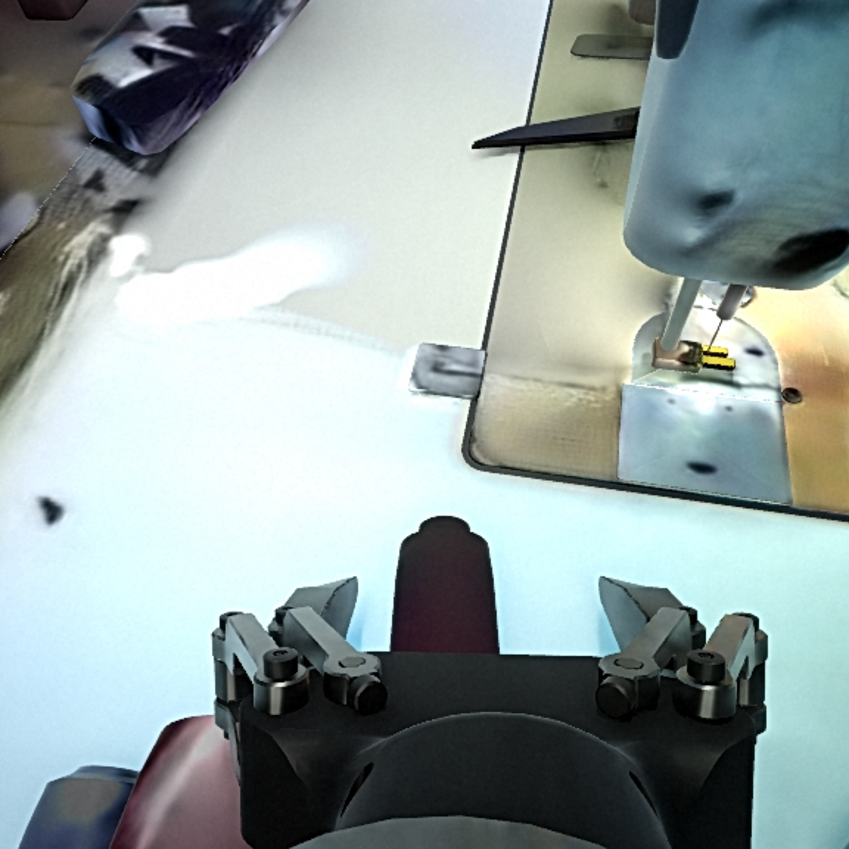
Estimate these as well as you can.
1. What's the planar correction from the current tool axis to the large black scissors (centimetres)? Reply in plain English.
Move the gripper 5.7 centimetres right and 21.3 centimetres up.
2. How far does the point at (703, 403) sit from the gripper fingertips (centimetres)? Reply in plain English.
The point at (703, 403) is 13.1 centimetres away.
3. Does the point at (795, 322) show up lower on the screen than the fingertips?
No.
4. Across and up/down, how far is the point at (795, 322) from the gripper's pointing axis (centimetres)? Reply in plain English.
The in-plane displacement from the gripper axis to the point at (795, 322) amounts to 14.9 centimetres right and 9.8 centimetres up.
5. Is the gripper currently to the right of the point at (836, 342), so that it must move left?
No.
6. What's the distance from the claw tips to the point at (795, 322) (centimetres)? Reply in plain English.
The point at (795, 322) is 20.0 centimetres away.
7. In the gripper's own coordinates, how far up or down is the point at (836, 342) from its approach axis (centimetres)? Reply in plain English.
The up/down move of the end effector in its own frame that lines it up with the point at (836, 342) is 8.8 centimetres up.
